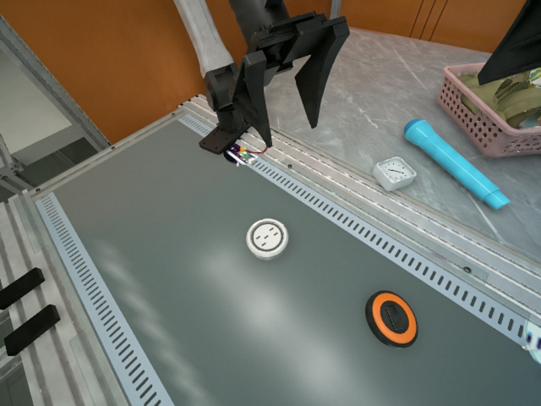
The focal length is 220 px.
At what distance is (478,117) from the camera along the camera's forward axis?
457mm

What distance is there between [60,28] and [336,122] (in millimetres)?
620

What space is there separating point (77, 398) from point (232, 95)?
1.472 ft

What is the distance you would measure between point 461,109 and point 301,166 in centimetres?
39.0

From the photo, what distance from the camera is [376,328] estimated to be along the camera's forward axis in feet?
0.914

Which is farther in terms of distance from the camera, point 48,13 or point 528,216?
point 48,13

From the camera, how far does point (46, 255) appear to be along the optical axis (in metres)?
0.418

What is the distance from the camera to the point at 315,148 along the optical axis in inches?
20.34

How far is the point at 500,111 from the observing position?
449 mm

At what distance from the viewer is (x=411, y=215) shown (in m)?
0.397

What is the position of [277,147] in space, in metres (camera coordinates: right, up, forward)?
(0.018, 0.137, 0.533)

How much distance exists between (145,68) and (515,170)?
2.876 ft

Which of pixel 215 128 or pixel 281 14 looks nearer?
pixel 281 14

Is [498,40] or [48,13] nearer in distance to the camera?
[48,13]

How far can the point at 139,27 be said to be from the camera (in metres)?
0.515

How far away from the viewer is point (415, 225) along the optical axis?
1.284 feet

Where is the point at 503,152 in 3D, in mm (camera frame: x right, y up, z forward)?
(470, 102, 437)
